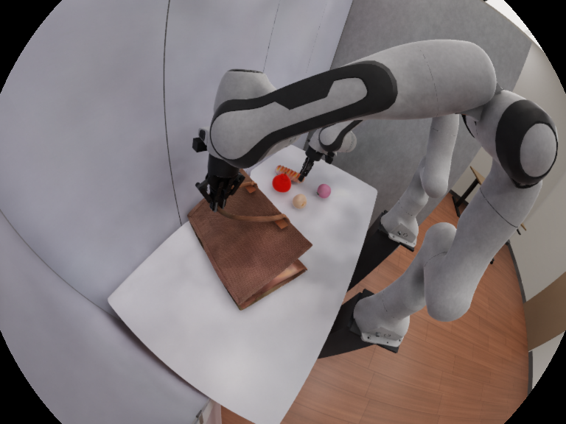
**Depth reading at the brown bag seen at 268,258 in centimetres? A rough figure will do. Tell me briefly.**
55 cm from the camera.

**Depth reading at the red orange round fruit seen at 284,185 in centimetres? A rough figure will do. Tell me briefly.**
88 cm from the camera.

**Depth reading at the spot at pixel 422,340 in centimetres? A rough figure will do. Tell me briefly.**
125 cm from the camera.

